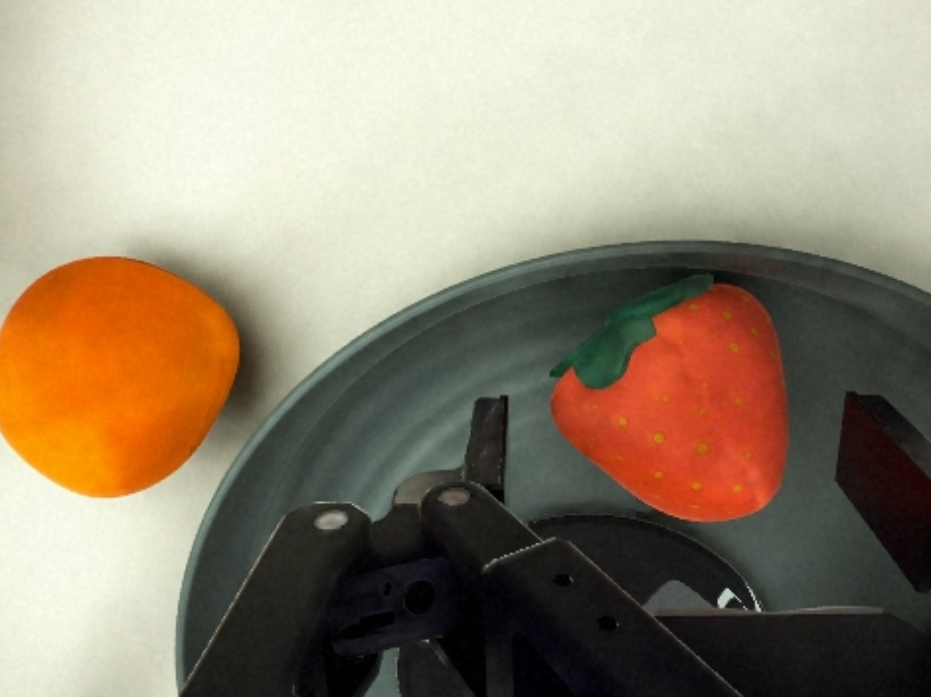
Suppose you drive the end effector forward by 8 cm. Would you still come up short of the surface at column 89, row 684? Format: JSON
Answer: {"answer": false}
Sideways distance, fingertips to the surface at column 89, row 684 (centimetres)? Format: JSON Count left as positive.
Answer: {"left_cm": 17.2}
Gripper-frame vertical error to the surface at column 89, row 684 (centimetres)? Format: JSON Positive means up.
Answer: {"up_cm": -11.7}
